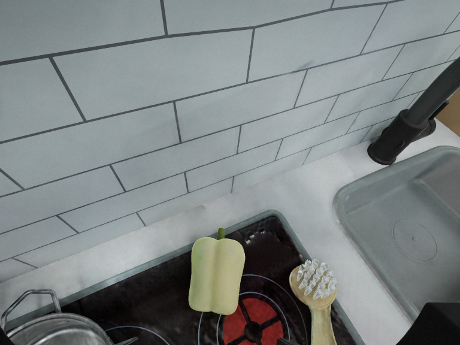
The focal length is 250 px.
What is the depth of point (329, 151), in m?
0.320
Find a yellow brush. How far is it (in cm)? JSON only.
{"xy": [312, 282], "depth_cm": 20.7}
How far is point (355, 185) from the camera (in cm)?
29.6
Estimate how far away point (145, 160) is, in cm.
17.8
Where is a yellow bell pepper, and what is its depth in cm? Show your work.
Position in the image: (208, 286)
Opposite edges: (210, 311), (222, 228)
Size in the image = sqrt((222 - 210)^2 + (311 - 228)^2) = 84 px
True size ≈ 6.8 cm
Distance = focal length * true size / size in the image = 250 * 6.8 / 84 = 20.2 cm
